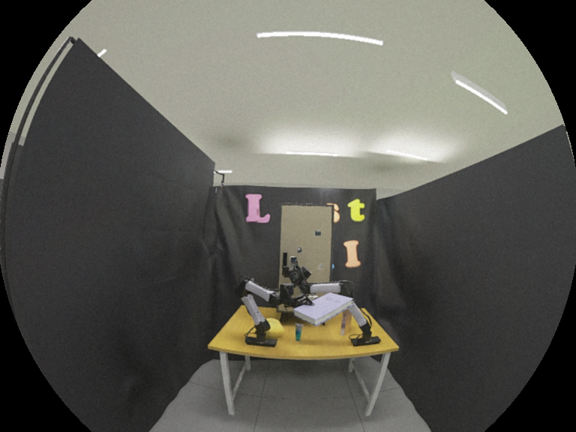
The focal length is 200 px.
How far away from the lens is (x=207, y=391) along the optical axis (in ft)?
3.937

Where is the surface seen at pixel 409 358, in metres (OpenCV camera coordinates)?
(1.077, 1.256, 1.232)

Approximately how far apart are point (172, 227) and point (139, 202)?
1.369ft

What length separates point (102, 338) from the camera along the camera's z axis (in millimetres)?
550

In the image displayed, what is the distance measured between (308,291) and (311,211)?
1.869 feet

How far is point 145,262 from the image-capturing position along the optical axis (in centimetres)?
102.8

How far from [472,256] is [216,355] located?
246.5 centimetres

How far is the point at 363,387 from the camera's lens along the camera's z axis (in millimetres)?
1171

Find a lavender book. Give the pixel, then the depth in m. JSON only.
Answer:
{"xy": [316, 312], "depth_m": 0.821}

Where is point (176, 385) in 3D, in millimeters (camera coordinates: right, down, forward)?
(-945, 1435, 1087)

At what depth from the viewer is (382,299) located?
6.115 ft

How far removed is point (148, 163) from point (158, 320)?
107.5 centimetres

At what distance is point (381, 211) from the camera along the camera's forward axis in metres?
2.110

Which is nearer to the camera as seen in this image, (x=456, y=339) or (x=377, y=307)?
(x=456, y=339)

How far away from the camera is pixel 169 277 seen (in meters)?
1.275

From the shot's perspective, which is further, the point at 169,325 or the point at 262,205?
the point at 262,205

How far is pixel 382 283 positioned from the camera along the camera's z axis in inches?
74.82

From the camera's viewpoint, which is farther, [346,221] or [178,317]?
[346,221]
